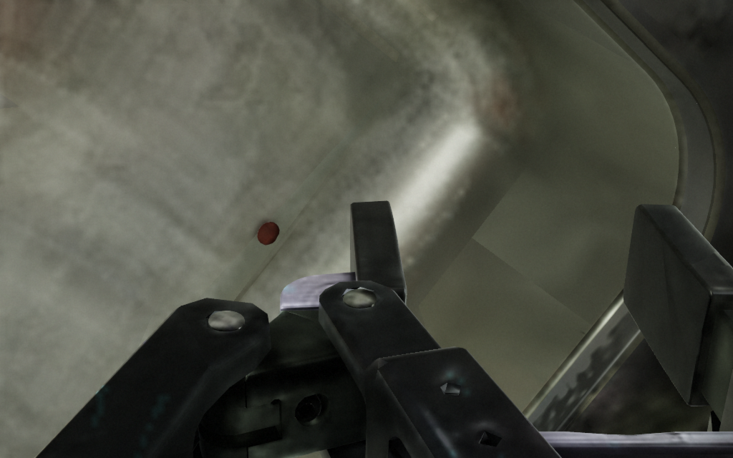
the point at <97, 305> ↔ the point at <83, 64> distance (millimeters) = 94
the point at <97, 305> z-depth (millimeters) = 334
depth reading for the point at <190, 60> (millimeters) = 308
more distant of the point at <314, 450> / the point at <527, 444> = point at <314, 450>
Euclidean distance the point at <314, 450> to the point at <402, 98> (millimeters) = 231
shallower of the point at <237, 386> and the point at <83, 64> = point at <237, 386>
